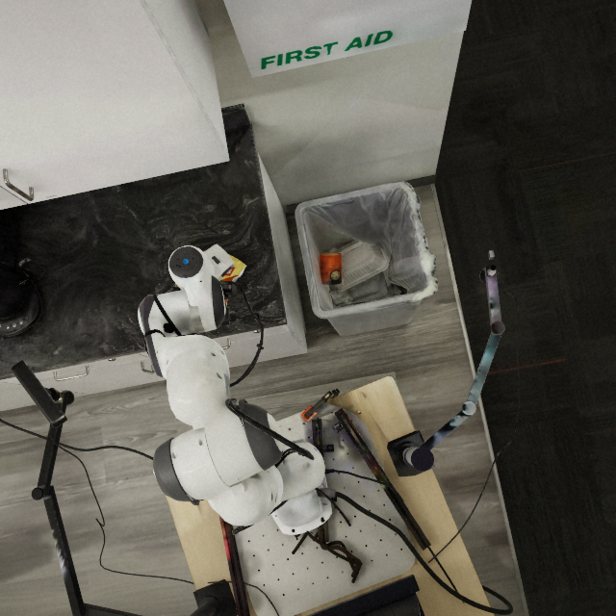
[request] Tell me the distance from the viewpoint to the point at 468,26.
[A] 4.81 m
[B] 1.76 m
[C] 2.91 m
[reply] [C]
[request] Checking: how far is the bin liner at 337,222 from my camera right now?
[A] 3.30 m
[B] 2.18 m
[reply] [B]
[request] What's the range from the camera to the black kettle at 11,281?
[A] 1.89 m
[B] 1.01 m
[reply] [A]
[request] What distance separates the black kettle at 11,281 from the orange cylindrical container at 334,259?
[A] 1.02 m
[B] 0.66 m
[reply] [A]
